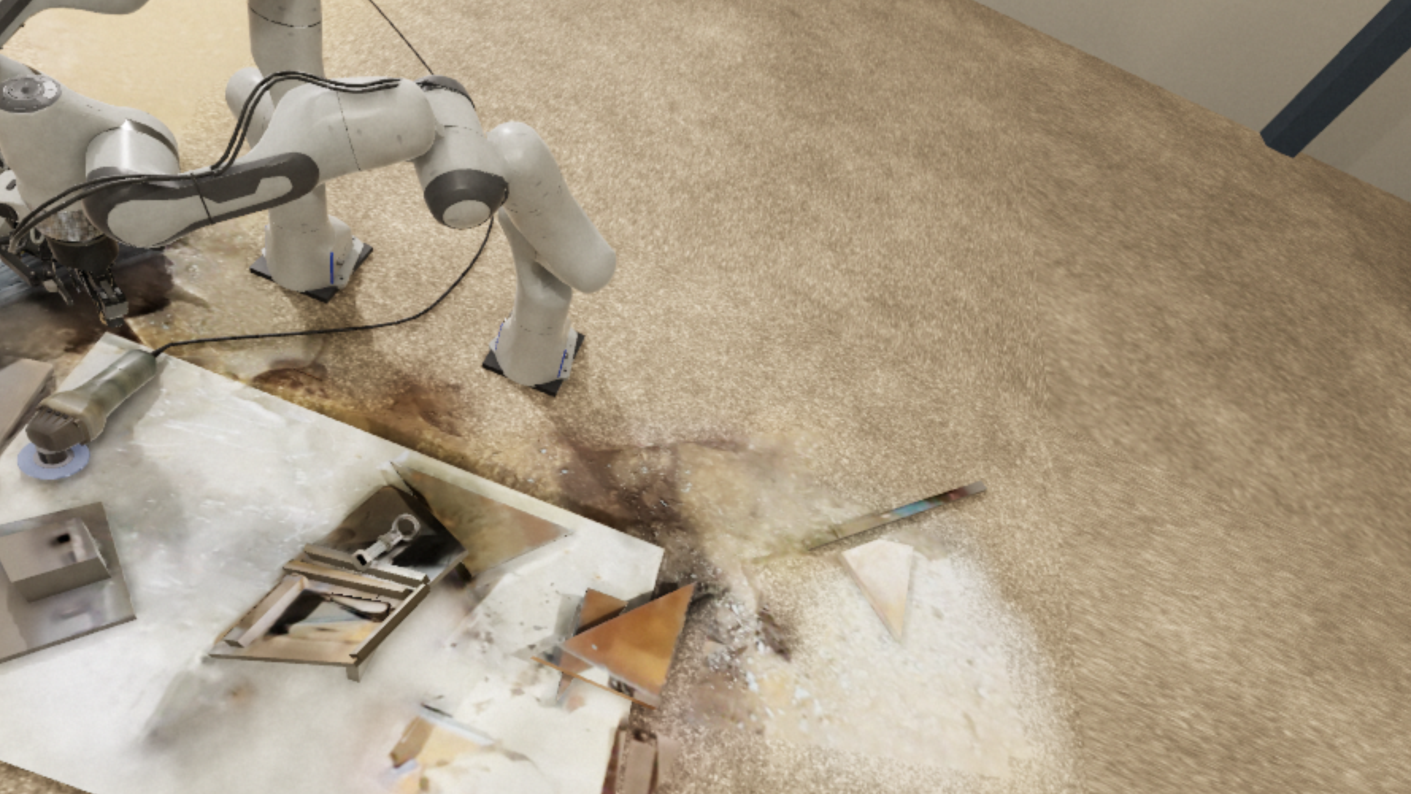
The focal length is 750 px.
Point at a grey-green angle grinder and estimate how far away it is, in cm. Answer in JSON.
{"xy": [43, 456], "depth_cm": 120.7}
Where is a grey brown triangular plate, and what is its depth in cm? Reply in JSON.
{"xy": [483, 531], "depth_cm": 137.3}
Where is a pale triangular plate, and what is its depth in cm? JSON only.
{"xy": [868, 572], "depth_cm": 158.2}
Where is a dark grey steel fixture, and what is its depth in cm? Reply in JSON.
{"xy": [48, 578], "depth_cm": 107.9}
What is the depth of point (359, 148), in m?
0.960
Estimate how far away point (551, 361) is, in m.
1.591
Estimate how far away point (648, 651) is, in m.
1.317
